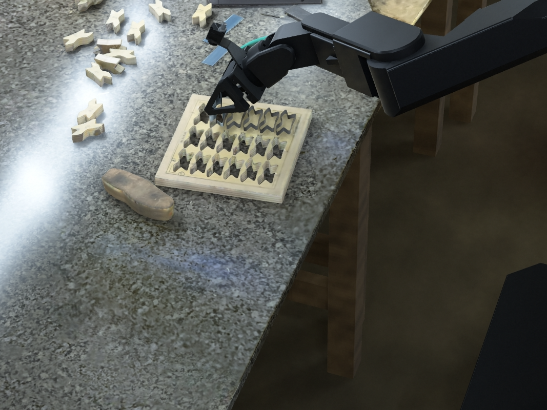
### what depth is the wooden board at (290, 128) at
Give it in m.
2.45 m

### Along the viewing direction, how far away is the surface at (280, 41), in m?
2.34 m

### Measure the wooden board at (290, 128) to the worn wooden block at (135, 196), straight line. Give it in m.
0.30 m

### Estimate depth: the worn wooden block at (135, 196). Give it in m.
2.33 m

